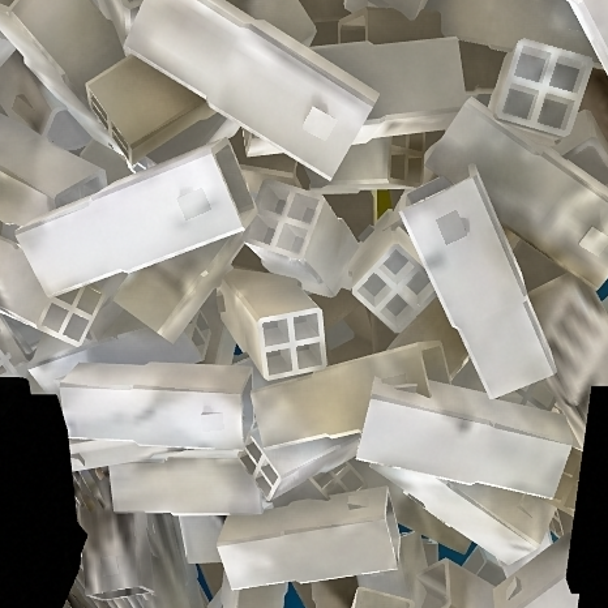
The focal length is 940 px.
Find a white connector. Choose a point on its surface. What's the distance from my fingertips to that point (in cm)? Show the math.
Where the fingertips would meet: pixel (333, 481), depth ≈ 6.9 cm
White connector: pixel (499, 292), depth ≈ 11.0 cm
Ahead = object depth - fingertip depth = 11.0 - 6.9 = 4.1 cm
Right of the fingertips ≈ 2.0 cm
Down from the fingertips ≈ -2.0 cm
Distance = sqrt(ahead^2 + right^2 + down^2) = sqrt(4.1^2 + 2.0^2 + (-2.0)^2) = 5.0 cm
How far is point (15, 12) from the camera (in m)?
0.10
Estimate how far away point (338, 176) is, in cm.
12.6
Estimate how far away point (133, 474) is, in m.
0.15
